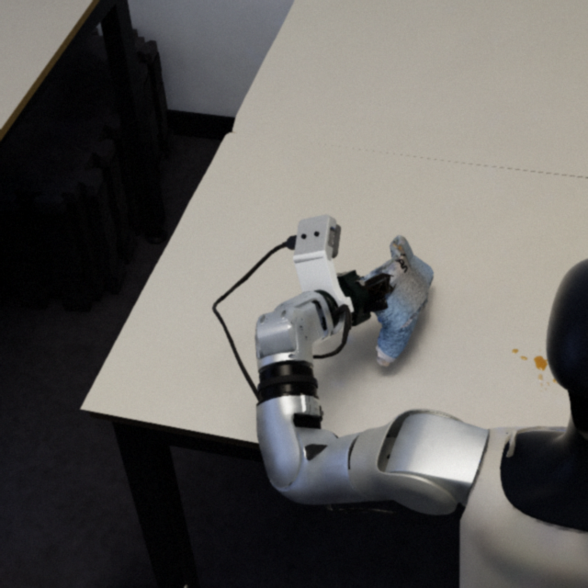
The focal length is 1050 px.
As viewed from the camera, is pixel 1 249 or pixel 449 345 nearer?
pixel 449 345

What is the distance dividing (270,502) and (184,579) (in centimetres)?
52.9

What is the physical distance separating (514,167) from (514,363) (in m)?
0.407

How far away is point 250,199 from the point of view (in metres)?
1.610

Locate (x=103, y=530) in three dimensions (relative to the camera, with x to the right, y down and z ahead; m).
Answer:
(-0.381, 0.473, 2.104)

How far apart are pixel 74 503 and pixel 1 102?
83.0 centimetres

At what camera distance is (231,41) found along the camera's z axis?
278.3 cm

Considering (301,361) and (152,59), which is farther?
(152,59)

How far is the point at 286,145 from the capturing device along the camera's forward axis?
1703 mm

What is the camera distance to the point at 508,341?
1.377 meters

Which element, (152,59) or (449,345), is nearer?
(449,345)

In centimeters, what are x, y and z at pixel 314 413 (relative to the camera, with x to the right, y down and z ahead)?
(2.1, 12.4, 108.9)

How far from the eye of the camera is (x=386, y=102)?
1.775 meters

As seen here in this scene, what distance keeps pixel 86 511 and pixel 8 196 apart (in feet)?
2.371

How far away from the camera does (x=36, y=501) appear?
2.162m

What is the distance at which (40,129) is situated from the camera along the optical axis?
8.263ft

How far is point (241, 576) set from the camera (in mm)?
2016
